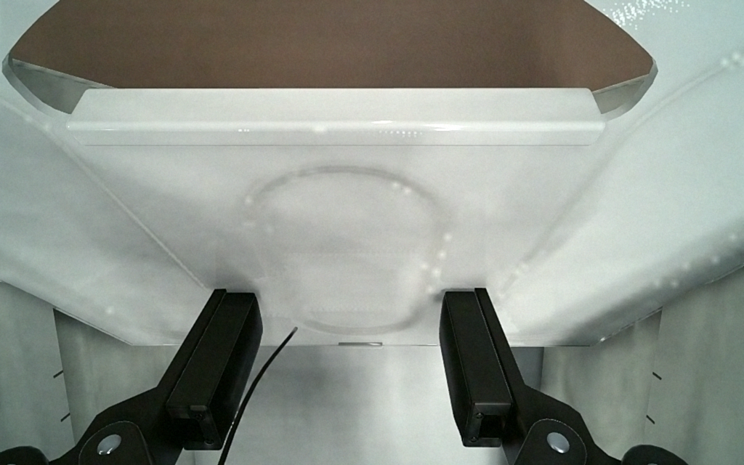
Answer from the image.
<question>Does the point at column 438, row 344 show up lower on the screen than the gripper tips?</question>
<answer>yes</answer>
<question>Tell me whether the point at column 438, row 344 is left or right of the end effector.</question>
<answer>right</answer>
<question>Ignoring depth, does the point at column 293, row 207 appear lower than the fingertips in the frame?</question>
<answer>no</answer>
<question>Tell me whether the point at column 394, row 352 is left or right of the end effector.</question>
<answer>right</answer>
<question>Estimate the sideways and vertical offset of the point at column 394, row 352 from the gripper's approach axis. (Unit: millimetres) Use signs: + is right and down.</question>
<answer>(24, 113)</answer>
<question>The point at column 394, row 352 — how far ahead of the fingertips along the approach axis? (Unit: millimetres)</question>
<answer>71</answer>
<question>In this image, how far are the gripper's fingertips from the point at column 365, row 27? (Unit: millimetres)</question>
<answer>182</answer>
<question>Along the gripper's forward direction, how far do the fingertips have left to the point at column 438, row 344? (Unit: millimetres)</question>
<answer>31</answer>
